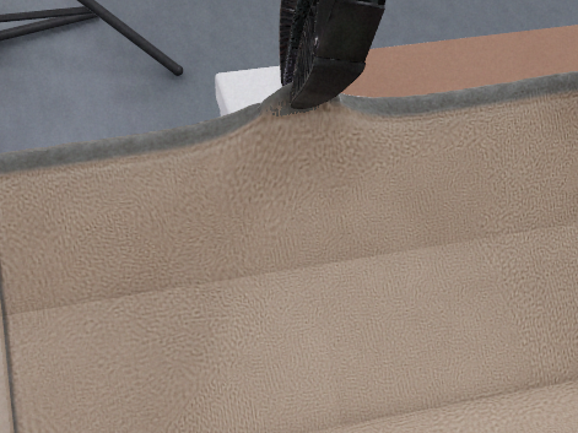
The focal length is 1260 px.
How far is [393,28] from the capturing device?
2.570 m

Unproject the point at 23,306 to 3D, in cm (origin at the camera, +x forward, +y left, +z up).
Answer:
(64.6, 13.5, -4.5)

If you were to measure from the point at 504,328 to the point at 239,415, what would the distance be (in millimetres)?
152

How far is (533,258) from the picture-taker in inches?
27.30

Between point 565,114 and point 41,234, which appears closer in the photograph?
point 41,234

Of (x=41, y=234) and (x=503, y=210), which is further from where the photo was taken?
(x=503, y=210)

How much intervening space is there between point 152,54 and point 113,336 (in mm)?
1781

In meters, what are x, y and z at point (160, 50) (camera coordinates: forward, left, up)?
(2.393, 0.247, 0.317)

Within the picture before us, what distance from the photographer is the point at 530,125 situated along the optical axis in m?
0.684

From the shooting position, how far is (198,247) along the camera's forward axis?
0.659 metres

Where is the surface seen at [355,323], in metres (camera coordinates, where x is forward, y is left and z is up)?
(0.673, -0.035, -0.056)

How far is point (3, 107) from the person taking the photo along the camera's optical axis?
7.659ft

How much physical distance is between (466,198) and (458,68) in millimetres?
912

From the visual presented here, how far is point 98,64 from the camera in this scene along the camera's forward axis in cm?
245.5

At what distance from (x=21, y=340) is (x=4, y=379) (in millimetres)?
21

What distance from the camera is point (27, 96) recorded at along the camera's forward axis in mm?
2364

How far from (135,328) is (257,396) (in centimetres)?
7.2

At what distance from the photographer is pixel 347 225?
67.3 cm

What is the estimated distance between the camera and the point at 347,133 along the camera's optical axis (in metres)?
0.658

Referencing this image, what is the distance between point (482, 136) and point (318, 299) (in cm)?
12.5
